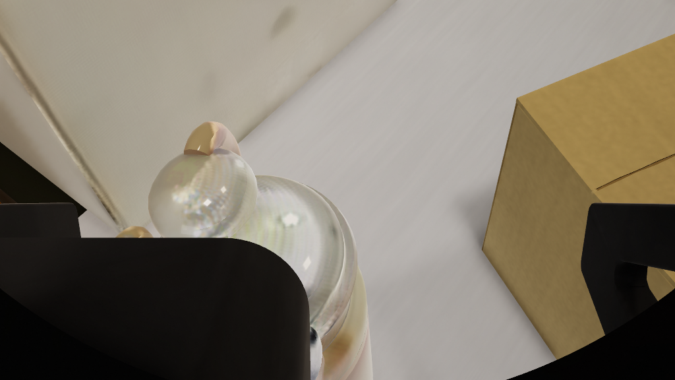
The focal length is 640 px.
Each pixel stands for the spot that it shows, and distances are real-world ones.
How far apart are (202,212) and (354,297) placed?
2.62 inches

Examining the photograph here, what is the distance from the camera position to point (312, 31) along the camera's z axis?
43.6 centimetres

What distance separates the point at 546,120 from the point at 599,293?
15.5 centimetres

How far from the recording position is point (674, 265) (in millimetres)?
94

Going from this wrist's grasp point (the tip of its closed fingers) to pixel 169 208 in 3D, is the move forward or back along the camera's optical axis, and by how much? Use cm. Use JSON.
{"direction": "forward", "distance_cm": 6.2}

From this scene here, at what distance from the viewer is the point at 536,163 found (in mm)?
275

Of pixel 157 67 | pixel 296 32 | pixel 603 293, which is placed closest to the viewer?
pixel 603 293

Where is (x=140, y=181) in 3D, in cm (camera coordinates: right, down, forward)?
(-11.5, -0.5, 37.5)

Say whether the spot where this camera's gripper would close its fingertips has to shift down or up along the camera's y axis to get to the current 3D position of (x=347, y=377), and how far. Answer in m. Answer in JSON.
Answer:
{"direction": "down", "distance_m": 0.059}

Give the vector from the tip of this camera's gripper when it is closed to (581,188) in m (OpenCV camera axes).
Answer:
(0.096, -0.010, 0.123)

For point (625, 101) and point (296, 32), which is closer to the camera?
point (625, 101)

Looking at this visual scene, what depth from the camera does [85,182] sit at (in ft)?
1.145

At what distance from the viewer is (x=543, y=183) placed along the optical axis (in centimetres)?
27.6

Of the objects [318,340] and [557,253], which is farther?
[557,253]

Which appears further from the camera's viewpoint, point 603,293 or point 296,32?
point 296,32

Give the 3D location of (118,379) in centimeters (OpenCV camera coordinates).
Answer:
(-0.6, 0.5, 1.7)

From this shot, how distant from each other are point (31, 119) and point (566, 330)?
28.4 cm

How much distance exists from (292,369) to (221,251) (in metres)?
0.010

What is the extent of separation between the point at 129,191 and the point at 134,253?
34.4cm

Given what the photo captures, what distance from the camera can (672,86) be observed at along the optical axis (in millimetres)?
269

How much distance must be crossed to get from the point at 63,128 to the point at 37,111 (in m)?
0.015

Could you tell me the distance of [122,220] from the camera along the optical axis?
0.379 meters

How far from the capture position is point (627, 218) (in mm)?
108

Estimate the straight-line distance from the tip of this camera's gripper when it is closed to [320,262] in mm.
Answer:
67

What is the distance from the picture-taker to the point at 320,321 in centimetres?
19.3

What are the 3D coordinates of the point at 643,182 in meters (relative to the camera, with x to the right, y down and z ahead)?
(0.116, -0.003, 0.244)

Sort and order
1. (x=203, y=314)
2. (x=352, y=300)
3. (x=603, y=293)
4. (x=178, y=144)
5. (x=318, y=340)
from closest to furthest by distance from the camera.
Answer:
1. (x=203, y=314)
2. (x=603, y=293)
3. (x=318, y=340)
4. (x=352, y=300)
5. (x=178, y=144)
